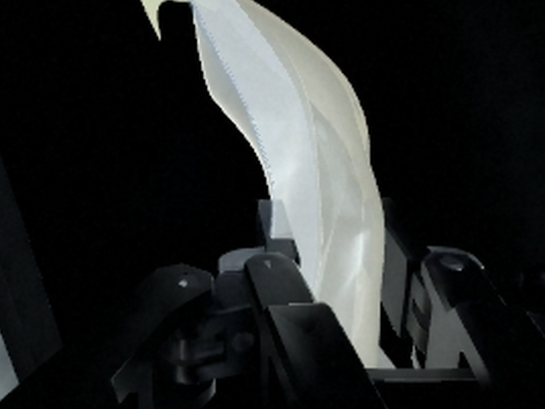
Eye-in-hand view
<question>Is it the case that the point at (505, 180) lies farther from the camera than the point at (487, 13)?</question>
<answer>yes</answer>
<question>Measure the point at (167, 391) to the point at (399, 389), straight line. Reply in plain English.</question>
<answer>Roughly 1.9 inches in a straight line.</answer>
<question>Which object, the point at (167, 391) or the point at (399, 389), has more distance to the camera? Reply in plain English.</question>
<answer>the point at (167, 391)</answer>
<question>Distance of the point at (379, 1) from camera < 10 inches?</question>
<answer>no</answer>
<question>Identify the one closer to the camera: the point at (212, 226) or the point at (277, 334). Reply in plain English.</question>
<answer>That's the point at (277, 334).</answer>
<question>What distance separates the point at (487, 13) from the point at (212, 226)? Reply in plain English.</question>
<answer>Estimated: 12.9 inches.</answer>
